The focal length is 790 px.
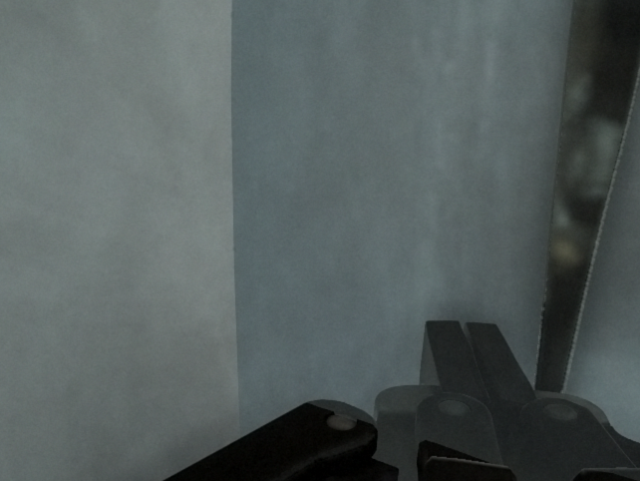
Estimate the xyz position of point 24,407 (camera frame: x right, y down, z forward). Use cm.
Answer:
(-3.7, 2.1, 9.5)

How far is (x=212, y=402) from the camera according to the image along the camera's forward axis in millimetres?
125

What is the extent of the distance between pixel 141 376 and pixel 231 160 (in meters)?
0.035

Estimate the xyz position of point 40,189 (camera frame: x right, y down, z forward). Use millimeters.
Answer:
(-33, -6, 93)

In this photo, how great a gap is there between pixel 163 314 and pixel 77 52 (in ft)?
0.127

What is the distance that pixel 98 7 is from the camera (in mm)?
96

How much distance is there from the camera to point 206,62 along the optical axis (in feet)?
0.371

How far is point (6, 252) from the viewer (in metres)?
0.090

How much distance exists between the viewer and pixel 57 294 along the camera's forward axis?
0.319ft

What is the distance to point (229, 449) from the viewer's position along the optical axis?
0.357ft

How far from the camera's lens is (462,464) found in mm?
100

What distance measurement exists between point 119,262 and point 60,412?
0.83 inches

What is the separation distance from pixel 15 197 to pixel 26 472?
3.5cm

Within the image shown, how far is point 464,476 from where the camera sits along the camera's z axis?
0.320 ft

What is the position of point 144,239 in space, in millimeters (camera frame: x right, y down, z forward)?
(-24, 0, 108)

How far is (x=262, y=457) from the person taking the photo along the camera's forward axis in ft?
0.352

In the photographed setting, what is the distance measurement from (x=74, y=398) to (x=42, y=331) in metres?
0.011
